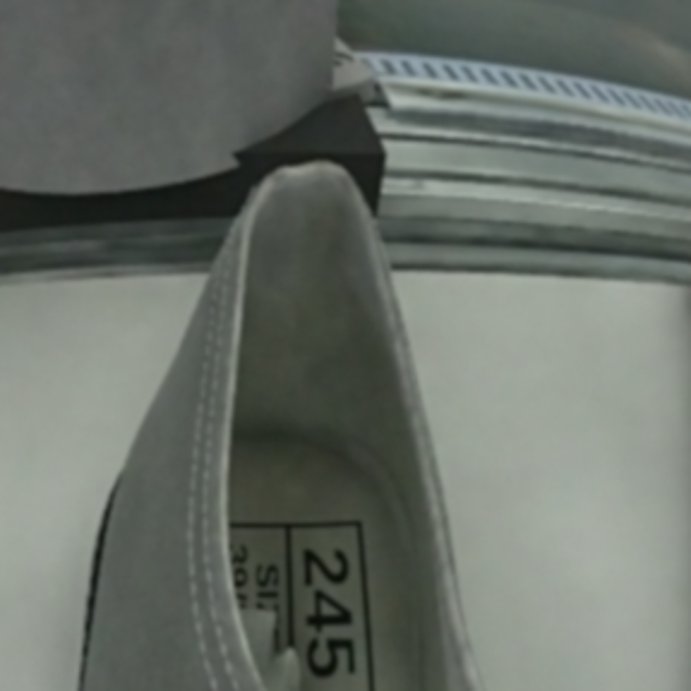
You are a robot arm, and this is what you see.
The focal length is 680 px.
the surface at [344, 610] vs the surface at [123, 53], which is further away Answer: The surface at [123, 53].
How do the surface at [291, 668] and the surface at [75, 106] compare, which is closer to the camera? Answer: The surface at [291, 668].
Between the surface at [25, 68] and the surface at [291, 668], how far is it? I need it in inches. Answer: 6.6 in.
